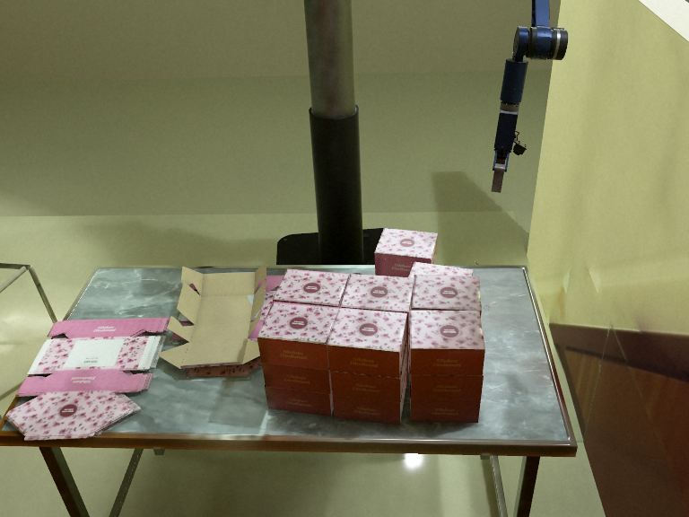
### In this picture, how far from the camera is the point at (411,210)? Round it. Answer in a sentence.
Seen from the camera, the point at (411,210) lies at a depth of 11 ft.

### Estimate how far the point at (459,199) lies from the point at (18,472) in the physical scene. Round it. Answer in a sentence.
The segment joining the point at (18,472) and the point at (459,199) has a length of 8 ft.

### The point at (459,199) is further than the point at (404,351) by how much? Round it. Answer in a sentence.
Depth-wise, the point at (459,199) exceeds the point at (404,351) by 7 ft.

